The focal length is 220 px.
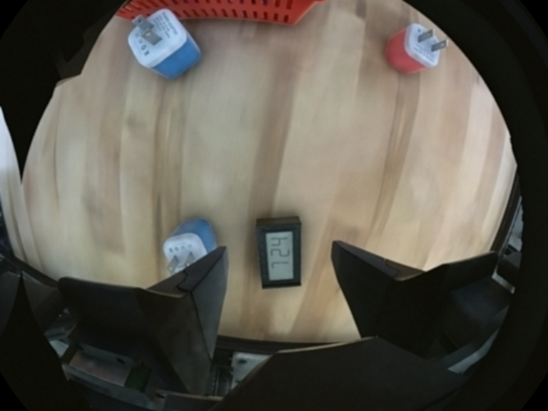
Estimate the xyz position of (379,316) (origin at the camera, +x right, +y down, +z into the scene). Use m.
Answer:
(0.038, 0.040, 0.067)

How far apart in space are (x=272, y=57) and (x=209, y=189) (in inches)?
4.25

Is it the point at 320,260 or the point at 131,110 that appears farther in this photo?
the point at 320,260

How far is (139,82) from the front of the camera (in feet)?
0.43

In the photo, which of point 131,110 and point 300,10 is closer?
point 300,10

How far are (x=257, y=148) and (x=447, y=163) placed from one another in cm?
17.6

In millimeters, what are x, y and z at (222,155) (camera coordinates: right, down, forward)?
(-37, -36, 153)

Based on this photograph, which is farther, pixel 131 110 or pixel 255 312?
pixel 255 312

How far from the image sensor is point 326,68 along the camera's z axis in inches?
5.34

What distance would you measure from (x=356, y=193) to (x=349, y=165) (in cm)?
2.3

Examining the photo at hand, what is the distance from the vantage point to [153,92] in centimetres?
13.4

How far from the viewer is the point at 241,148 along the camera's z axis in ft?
0.50

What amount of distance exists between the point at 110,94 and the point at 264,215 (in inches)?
6.49

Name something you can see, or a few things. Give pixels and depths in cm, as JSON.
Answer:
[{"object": "adapter", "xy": [175, 48], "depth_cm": 9.4}]

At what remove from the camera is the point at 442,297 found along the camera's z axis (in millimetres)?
42

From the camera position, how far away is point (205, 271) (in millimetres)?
76

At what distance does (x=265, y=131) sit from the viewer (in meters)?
0.15

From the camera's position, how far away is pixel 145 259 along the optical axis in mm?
177
